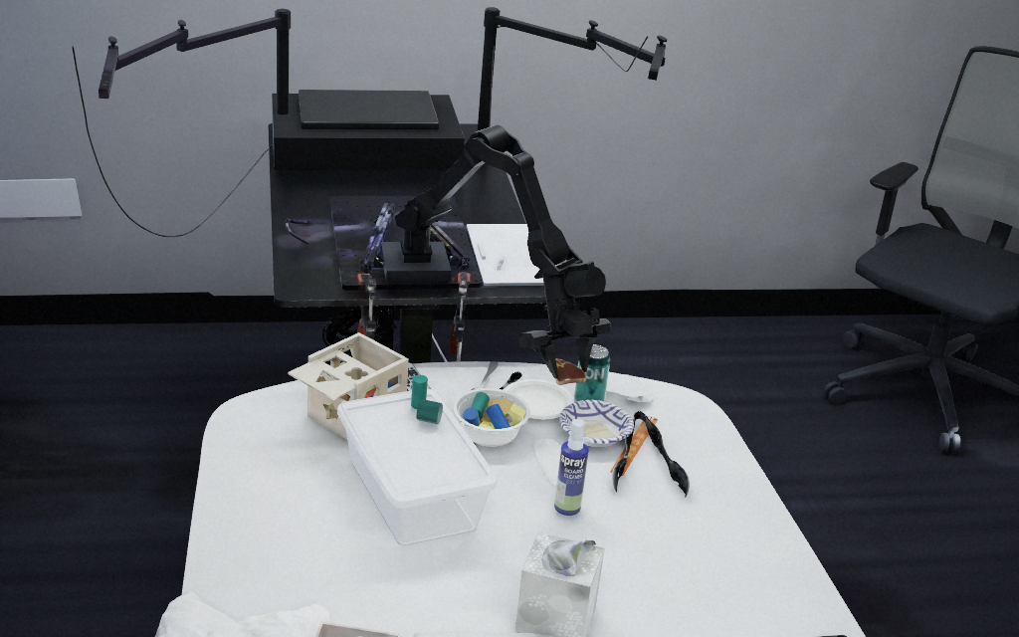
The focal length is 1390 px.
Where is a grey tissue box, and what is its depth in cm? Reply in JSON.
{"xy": [566, 612], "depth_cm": 225.5}
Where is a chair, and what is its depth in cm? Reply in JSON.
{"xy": [973, 293], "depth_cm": 410.1}
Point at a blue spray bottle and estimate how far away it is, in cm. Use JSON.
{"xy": [571, 450], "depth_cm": 252.9}
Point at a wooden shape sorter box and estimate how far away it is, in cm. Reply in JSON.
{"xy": [321, 387], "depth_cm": 266.3}
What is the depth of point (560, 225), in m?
4.619
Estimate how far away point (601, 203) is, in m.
4.604
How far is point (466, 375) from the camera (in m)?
2.992
